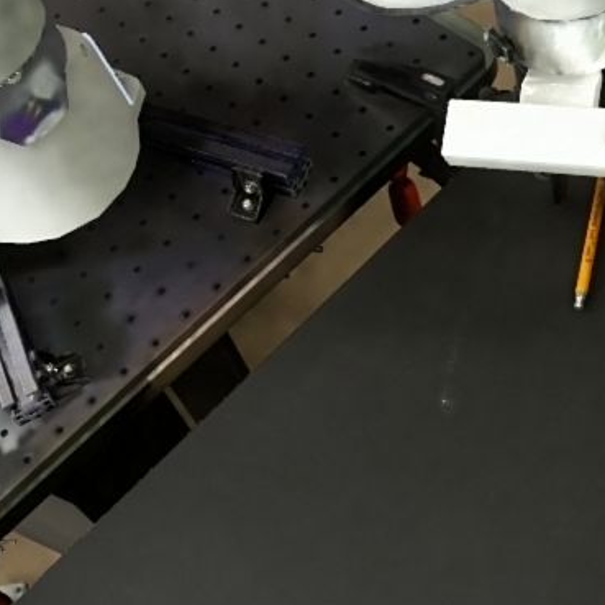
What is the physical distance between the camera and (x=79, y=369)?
887 millimetres

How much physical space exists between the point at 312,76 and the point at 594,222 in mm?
260

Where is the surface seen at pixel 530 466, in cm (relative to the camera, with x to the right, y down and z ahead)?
(14.4, 10.4, 79.4)

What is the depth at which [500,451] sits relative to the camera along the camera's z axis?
2.638ft

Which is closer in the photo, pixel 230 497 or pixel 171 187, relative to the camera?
pixel 230 497

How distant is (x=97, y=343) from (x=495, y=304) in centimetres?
28.6

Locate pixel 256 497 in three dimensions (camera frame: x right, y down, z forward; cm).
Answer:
(-3.0, 12.9, 82.8)

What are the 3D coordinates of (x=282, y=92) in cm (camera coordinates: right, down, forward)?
(-1.6, -16.7, 98.3)

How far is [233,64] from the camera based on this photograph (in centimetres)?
101.0

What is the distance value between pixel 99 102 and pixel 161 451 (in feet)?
1.98

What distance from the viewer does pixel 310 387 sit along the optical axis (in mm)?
860

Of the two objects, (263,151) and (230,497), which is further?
(263,151)

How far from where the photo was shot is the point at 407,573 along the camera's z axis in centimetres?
77.8

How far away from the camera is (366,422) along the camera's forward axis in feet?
2.75

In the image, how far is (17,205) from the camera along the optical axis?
2.879ft

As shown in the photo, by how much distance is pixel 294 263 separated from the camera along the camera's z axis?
3.045ft

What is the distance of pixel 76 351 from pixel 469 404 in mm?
283

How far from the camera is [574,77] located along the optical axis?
69.7 cm

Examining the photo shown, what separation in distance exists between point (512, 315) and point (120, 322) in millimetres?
281

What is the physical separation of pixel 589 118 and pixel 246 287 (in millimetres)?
316
